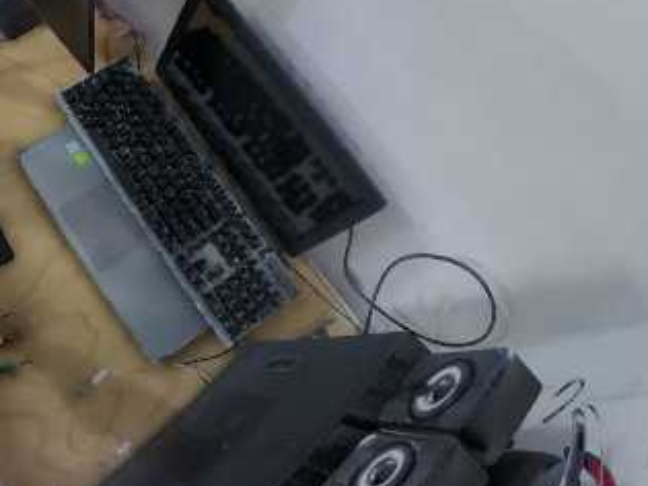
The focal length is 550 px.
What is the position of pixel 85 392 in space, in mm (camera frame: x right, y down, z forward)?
(-304, 213, 673)

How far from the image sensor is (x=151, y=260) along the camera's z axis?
2.402ft

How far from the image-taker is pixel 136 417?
0.697 m

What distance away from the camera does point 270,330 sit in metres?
0.807

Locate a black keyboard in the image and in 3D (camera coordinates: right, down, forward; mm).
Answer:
(223, 237), at (-142, -7, 764)

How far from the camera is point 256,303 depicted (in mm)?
762

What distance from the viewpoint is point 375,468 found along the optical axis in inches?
14.25

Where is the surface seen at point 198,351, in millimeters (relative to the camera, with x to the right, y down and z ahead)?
(-170, 156, 754)

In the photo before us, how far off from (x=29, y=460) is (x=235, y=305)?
35.3 cm

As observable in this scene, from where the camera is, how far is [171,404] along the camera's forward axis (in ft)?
2.368

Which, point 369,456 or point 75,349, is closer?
point 369,456

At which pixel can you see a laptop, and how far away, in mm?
[311,206], 720 mm

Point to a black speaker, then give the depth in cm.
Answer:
(472, 392), 35.6 cm

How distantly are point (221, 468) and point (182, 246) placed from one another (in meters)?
0.347

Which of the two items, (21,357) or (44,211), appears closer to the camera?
(21,357)

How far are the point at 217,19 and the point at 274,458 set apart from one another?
499mm

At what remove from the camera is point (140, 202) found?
2.347 ft

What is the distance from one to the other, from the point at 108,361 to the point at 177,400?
111 mm

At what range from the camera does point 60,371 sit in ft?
2.177

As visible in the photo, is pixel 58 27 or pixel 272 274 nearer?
pixel 58 27
